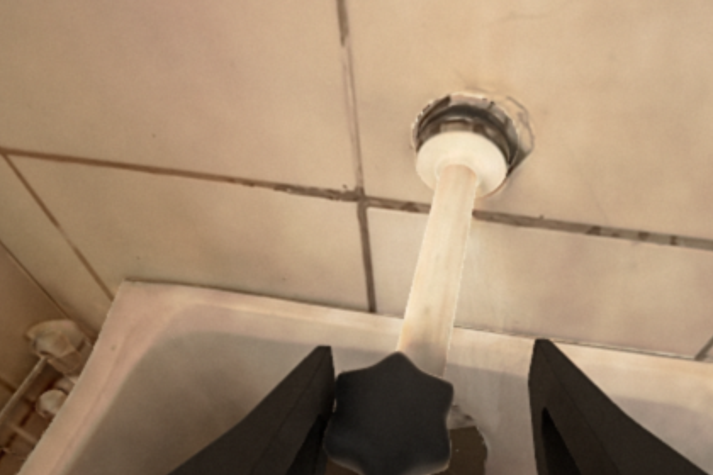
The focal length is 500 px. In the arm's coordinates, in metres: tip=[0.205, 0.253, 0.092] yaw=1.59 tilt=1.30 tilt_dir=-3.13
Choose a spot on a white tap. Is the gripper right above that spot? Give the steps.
White tap: pixel (467, 139)
Spot straight below the gripper: (428, 422)
Offset right in the image ≈ 0.014 m
Offset up in the image ≈ 0.119 m
Image right, in the arm's axes = (cos(yaw), sin(yaw)) = (cos(1.59), sin(1.59)) = (-0.019, 1.000)
Image up, in the arm's axes = (-sin(yaw), cos(yaw)) = (-1.000, -0.019)
Move = offset right × image right + offset up × image up = 0.014 × (-0.019, 1.000) + 0.119 × (-1.000, -0.019) = (-0.119, 0.012) m
Goal = tip + move = (0.205, 0.253) + (-0.119, 0.012) = (0.086, 0.265) m
Distance to move = √((-0.119)² + 0.012²) = 0.120 m
Lined up (within 0.02 m)? 0.120 ≥ 0.02, so no
